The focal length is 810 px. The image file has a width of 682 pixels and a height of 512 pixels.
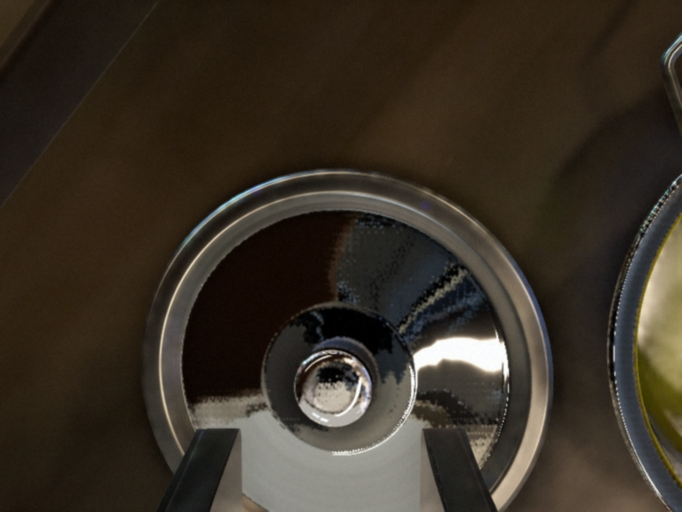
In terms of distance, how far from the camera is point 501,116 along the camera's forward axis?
18.1 cm

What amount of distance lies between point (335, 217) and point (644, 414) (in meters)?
0.08

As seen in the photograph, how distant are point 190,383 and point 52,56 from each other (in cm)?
14.3

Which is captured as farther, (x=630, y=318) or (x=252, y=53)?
(x=252, y=53)

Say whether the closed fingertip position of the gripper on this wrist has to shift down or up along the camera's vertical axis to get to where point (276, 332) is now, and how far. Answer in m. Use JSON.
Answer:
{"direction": "up", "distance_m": 0.020}

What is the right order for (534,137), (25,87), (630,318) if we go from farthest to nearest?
1. (534,137)
2. (630,318)
3. (25,87)

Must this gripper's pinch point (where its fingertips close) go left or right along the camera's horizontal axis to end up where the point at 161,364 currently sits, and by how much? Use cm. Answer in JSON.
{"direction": "left", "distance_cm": 4.2}

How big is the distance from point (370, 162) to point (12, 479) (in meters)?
0.13

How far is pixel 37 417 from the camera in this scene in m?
0.21

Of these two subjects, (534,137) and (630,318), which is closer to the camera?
(630,318)

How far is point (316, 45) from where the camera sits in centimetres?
18.6

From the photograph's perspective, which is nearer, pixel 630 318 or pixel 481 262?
pixel 630 318

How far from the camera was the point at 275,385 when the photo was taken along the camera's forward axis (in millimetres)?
193

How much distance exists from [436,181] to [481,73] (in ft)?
0.09

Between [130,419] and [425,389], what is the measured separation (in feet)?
0.25

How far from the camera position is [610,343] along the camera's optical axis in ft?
0.50

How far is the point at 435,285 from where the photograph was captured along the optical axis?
18.6cm

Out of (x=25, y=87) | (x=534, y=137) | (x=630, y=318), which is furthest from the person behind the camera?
(x=534, y=137)

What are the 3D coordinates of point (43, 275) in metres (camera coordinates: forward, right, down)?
(0.204, -0.075, 0.005)

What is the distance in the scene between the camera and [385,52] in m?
0.18

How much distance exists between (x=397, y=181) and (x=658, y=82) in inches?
2.36

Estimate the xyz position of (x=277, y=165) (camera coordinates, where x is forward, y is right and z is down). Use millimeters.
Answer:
(191, -15, -21)

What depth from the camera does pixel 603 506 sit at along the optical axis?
0.19 m

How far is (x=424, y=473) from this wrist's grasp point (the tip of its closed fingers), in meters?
0.02

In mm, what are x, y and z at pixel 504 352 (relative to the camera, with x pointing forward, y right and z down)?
(187, 38, 22)

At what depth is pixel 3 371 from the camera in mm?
210

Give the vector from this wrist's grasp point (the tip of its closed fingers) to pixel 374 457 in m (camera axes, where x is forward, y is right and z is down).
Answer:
(0.054, 0.010, 0.009)
